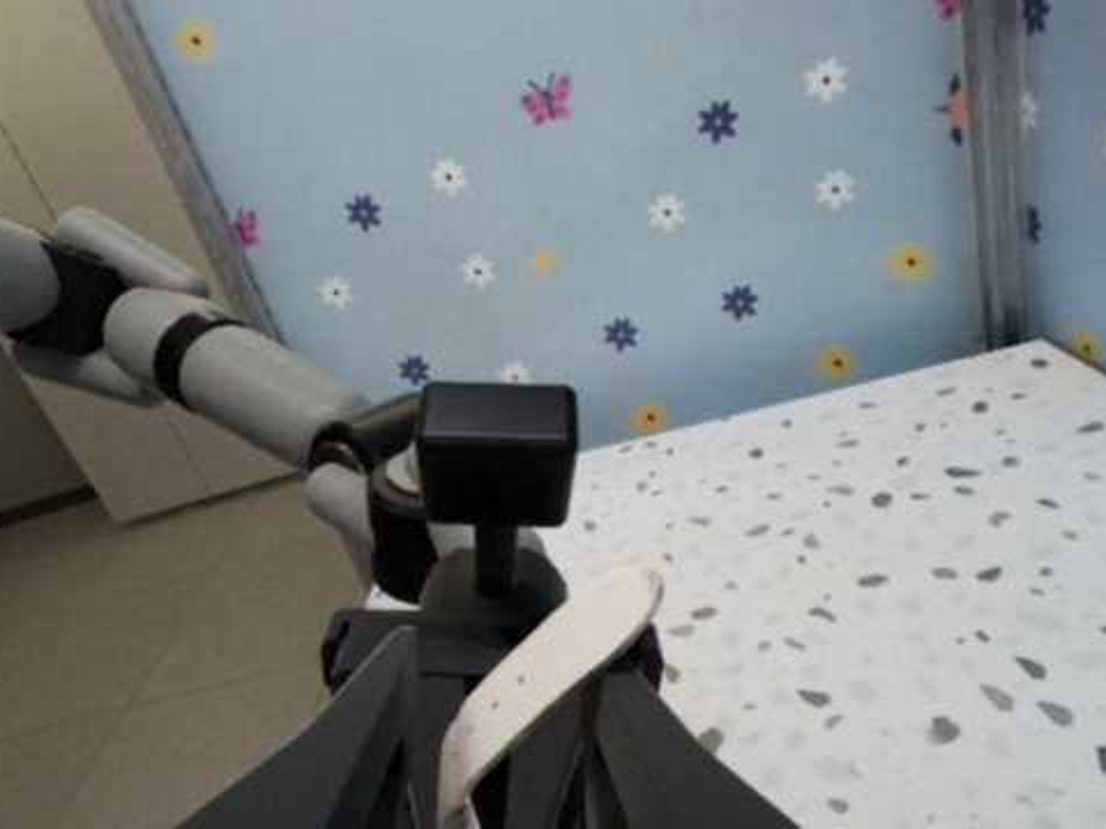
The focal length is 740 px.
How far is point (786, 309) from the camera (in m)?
0.793
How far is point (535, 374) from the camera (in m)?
0.853
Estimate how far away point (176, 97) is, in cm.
76.5
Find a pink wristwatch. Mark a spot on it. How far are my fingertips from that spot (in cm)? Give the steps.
Where the fingertips would meet: at (501, 662), depth ≈ 11.3 cm
Pink wristwatch: at (600, 613), depth ≈ 10.0 cm
Forward = object depth − fingertip depth = 10.0 − 11.3 = -1.3 cm
Right of the fingertips ≈ 1.3 cm
Down from the fingertips ≈ -1.1 cm
Total distance = √(forward² + right² + down²) = √((-1.3)² + 1.3² + (-1.1)²) = 2.1 cm
